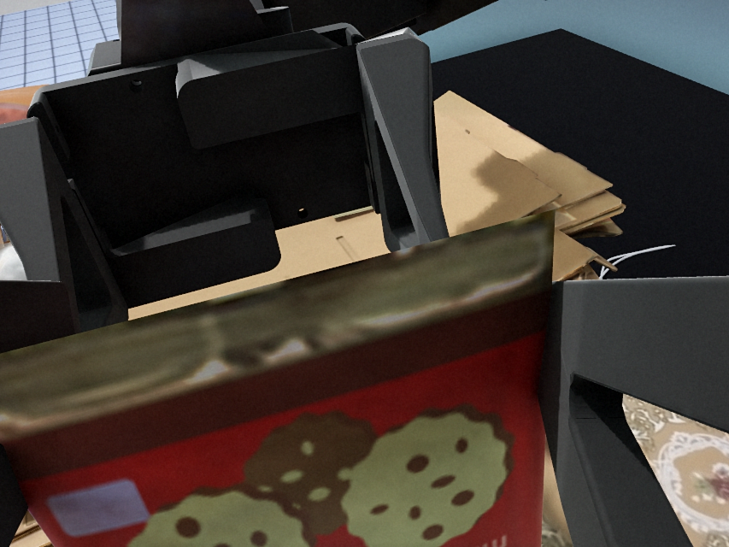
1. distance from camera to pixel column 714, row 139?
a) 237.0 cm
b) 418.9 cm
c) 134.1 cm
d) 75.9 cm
c
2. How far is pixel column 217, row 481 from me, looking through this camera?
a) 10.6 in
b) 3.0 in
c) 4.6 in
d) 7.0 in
b
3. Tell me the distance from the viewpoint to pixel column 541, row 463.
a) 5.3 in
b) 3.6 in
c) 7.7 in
b
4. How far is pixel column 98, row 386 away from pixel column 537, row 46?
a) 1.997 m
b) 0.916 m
a
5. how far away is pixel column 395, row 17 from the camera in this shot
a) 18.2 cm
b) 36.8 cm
b
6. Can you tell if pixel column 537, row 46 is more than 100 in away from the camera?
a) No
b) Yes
a
